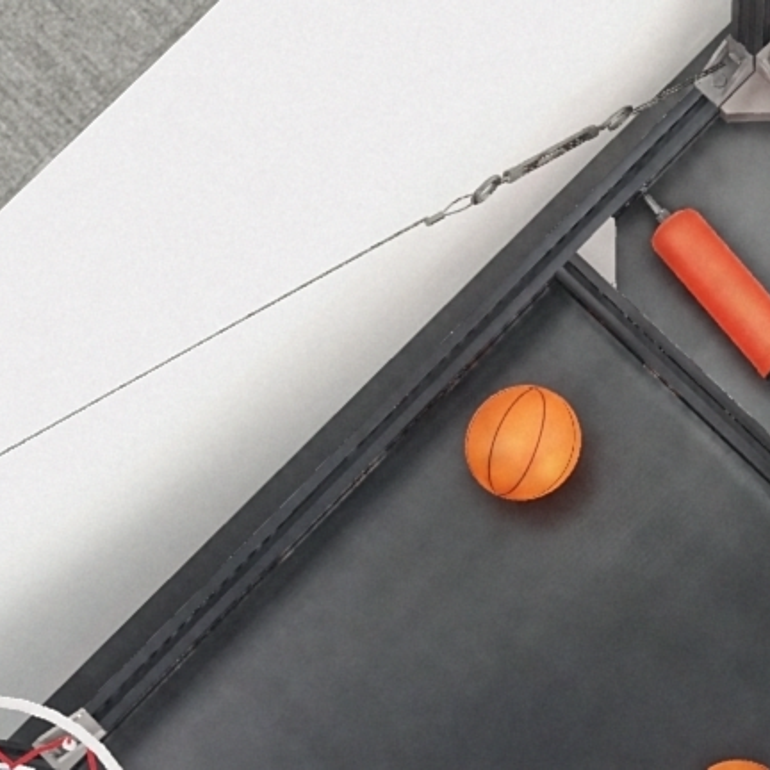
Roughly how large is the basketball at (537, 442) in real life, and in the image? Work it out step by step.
Real size ~ 6.6 cm
Edge pixels: (465, 442), (580, 442)
Size in pixels = 580 - 465 = 115 px
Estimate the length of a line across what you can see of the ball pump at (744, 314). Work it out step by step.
Real size ~ 3.3 cm
Edge pixels: (725, 331), (768, 294)
Size in pixels = sqrt((768 - 725)**2 + (331 - 294)**2) = 57 px
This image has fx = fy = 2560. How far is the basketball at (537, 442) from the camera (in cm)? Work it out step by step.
Depth = focal length * real size / size in pixels = 2560 * 6.6 / 115 = 146.9 cm
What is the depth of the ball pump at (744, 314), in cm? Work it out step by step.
Depth = focal length * real size / size in pixels = 2560 * 3.3 / 57 = 148.2 cm
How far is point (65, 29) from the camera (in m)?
2.374
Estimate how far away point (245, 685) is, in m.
1.505
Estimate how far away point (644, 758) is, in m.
1.480
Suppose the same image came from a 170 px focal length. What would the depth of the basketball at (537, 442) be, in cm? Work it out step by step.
Depth = focal length * real size / size in pixels = 170 * 6.6 / 115 = 9.8 cm
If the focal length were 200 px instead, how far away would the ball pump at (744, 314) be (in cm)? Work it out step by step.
Depth = focal length * real size / size in pixels = 200 * 3.3 / 57 = 11.6 cm
